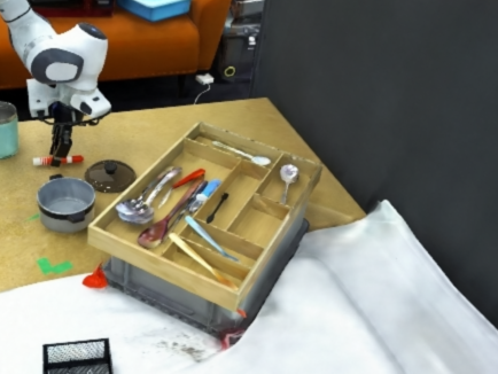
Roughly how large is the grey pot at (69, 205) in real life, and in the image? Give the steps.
Physical size ≈ 11.9 cm
Opposite edges: (38, 203), (95, 203)
Apparent size = 95 − 38 = 57 px
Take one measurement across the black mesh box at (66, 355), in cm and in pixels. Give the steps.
Physical size ≈ 11.4 cm
Opposite edges: (42, 355), (111, 355)
Apparent size = 111 − 42 = 69 px
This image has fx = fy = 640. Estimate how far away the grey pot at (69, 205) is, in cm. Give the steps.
Depth = focal length × physical size ÷ apparent size = 640 × 11.9 ÷ 57 = 133.6 cm
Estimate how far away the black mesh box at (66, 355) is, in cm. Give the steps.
Depth = focal length × physical size ÷ apparent size = 640 × 11.4 ÷ 69 = 105.7 cm
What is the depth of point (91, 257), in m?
1.311
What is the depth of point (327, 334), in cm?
110.7
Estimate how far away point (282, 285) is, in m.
1.198
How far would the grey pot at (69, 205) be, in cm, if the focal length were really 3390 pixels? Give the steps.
Depth = focal length × physical size ÷ apparent size = 3390 × 11.9 ÷ 57 = 707.7 cm
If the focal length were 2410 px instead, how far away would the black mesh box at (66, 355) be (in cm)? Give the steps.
Depth = focal length × physical size ÷ apparent size = 2410 × 11.4 ÷ 69 = 398.2 cm
